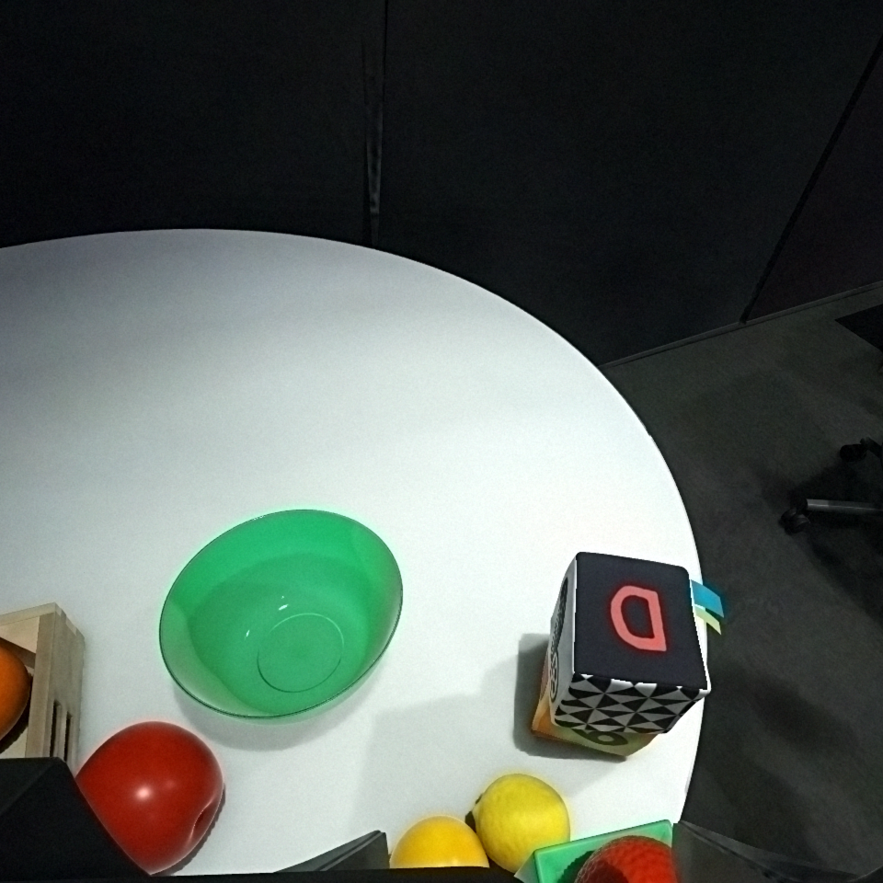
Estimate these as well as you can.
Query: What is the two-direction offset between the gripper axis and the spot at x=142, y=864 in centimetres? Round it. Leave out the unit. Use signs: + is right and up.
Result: (-20, -17)
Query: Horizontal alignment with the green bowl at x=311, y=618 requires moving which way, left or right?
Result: left
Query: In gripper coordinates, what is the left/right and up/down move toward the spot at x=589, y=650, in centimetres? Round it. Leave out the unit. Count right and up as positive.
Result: (4, -7)
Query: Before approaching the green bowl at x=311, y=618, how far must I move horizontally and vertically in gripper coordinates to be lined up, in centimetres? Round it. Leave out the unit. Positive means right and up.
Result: (-17, -14)
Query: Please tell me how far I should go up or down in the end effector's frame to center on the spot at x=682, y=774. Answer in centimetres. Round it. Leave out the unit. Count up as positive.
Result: -23
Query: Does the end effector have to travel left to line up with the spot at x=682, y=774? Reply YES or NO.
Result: NO.
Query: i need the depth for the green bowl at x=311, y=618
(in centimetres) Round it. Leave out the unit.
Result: 47
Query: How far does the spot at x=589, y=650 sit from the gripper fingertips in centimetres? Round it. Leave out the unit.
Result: 19
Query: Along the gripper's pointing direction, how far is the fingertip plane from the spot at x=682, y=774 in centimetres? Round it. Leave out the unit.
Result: 24
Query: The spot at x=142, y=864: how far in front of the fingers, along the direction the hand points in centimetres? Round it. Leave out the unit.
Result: 13
